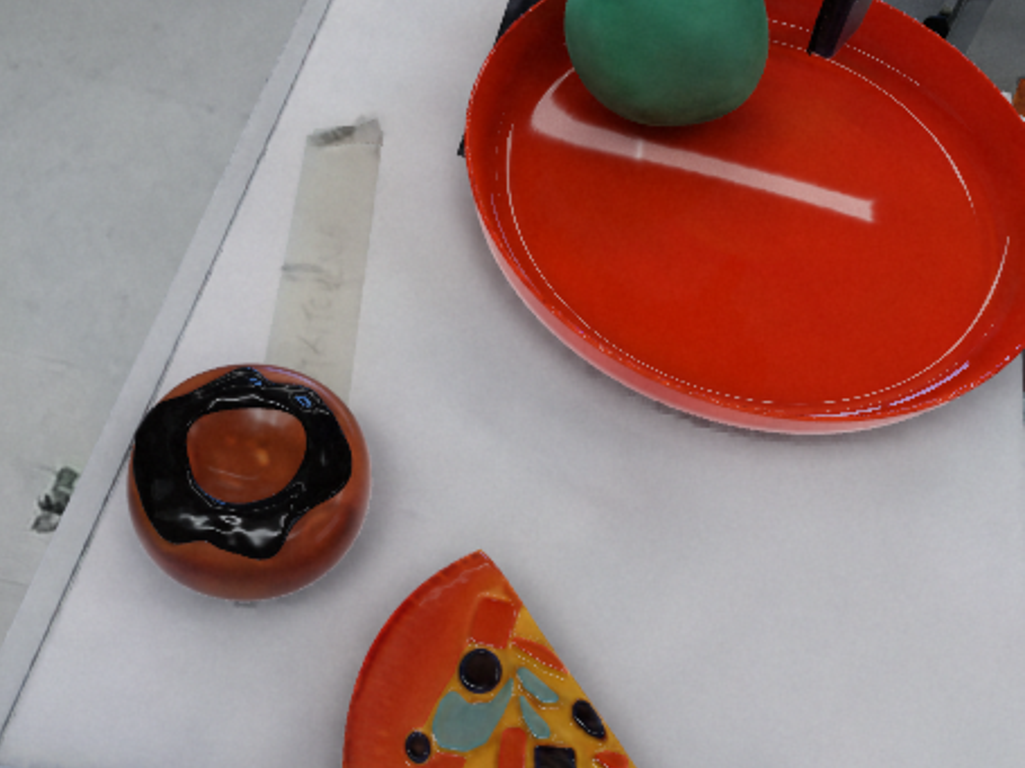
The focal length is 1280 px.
Side to side, the width of the brown donut toy near [278, 480] is about 5.9 centimetres.
Out of the brown donut toy near [278, 480] and the green egg shaped toy near [661, 23], the one further from the camera is the green egg shaped toy.
Along the camera's viewing axis, the orange pizza slice toy near [451, 685] is 29.0 centimetres out.
A straight line from the brown donut toy near [278, 480] to the green egg shaped toy near [661, 23] would be 17.3 centimetres long.
